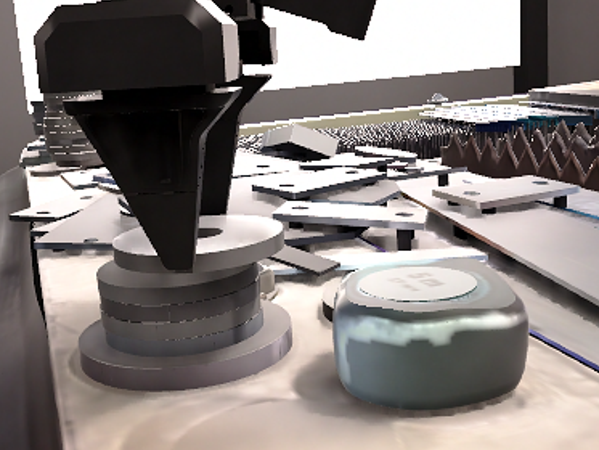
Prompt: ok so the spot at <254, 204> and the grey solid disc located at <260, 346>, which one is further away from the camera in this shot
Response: The spot at <254, 204>.

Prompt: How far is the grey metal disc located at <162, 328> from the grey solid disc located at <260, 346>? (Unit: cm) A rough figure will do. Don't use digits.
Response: Four centimetres.

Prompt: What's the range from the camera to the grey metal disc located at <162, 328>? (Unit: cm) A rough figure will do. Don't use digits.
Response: Thirty-six centimetres.

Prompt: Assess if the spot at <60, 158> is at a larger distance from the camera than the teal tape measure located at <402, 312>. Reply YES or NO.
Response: YES.

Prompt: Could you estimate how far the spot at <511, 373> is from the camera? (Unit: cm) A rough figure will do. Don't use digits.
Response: Thirty-three centimetres.

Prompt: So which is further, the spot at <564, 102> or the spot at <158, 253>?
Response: The spot at <564, 102>.

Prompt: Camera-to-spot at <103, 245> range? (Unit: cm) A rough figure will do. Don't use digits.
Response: Fifty-nine centimetres.

